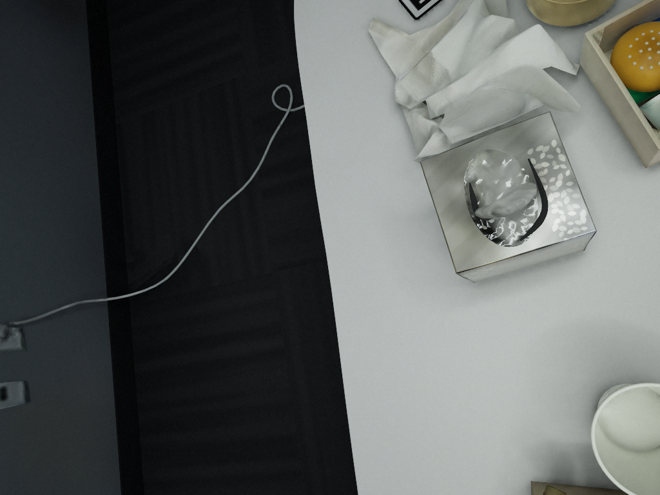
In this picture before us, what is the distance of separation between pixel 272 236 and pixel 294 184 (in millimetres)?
159

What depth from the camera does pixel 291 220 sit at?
56.48 inches

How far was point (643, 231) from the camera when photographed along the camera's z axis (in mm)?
503

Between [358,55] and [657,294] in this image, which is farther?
[358,55]

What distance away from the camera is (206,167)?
156.6 centimetres

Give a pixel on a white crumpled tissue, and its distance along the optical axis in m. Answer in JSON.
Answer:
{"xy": [479, 53], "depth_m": 0.539}

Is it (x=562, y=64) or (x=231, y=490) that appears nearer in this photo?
(x=562, y=64)

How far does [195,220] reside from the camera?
155.7cm

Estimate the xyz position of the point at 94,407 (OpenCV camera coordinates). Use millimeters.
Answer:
(-644, 436, 1414)

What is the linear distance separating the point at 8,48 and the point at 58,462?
1.10m

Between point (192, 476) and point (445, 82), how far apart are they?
131.2cm

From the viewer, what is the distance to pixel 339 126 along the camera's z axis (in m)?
0.64

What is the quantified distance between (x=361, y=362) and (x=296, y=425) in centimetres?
84.2

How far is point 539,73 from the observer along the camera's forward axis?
50.9 centimetres

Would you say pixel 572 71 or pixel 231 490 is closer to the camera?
pixel 572 71

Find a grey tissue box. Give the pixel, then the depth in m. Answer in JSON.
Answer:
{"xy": [515, 218], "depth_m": 0.422}

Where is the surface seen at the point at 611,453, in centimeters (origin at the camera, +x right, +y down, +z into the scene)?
(24.3, 17.8, 44.6)

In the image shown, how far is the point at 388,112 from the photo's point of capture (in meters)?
0.62

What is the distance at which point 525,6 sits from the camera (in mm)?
573
